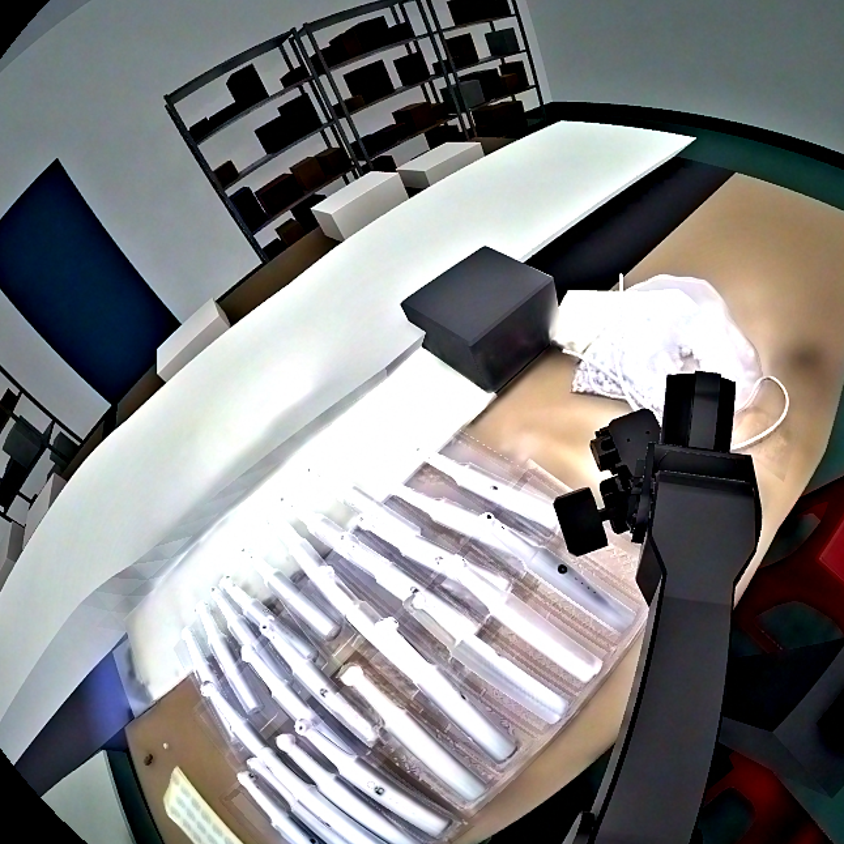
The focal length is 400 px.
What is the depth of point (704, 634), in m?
0.14
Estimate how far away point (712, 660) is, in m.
0.12
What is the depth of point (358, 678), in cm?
33.0
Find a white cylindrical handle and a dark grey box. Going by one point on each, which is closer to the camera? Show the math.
White cylindrical handle: pixel (454, 697), depth: about 31.9 cm
Dark grey box: pixel (510, 320), depth: about 54.1 cm
Comparison: 31.9 < 54.1
Answer: white cylindrical handle
